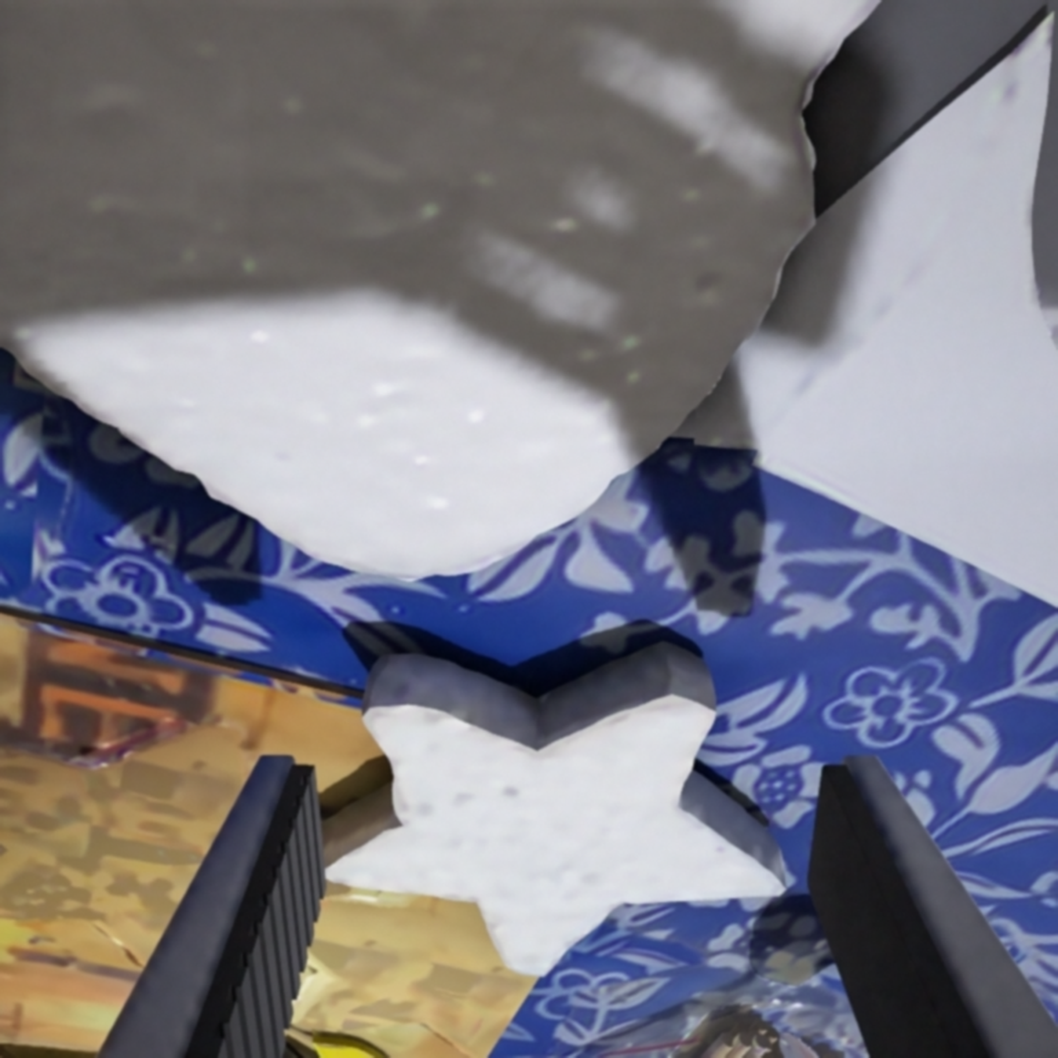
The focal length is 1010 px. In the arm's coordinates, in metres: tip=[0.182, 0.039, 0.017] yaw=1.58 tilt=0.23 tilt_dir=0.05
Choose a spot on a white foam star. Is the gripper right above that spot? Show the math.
White foam star: pixel (477, 816)
Where the gripper would land: (559, 651)
Offset right in the image ≈ -0.014 m
Offset up in the image ≈ -0.026 m
Image right, in the arm's axes = (cos(yaw), sin(yaw)) = (cos(1.58), sin(1.58)) = (-0.009, 1.000)
Image up, in the arm's axes = (-sin(yaw), cos(yaw)) = (-1.000, -0.009)
Move = offset right · image right + offset up · image up = -0.014 · (-0.009, 1.000) + (-0.026) · (-1.000, -0.009) = (0.026, -0.014) m
New position = tip + move = (0.182, 0.039) + (0.026, -0.014) = (0.208, 0.025) m
Length of the move = √(0.026² + (-0.014)²) = 0.030 m
Lined up (within 0.02 m)? 0.030 ≥ 0.02, so no
